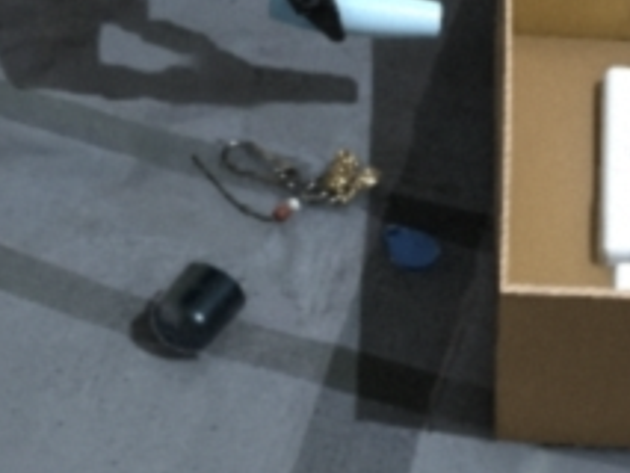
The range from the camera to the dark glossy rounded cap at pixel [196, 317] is 2.54 meters.
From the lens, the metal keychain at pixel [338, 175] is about 2.64 meters away.
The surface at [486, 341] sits 2.58 meters from the camera.
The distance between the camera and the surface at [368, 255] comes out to 2.62 meters.
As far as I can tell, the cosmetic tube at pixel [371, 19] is 2.62 meters from the camera.
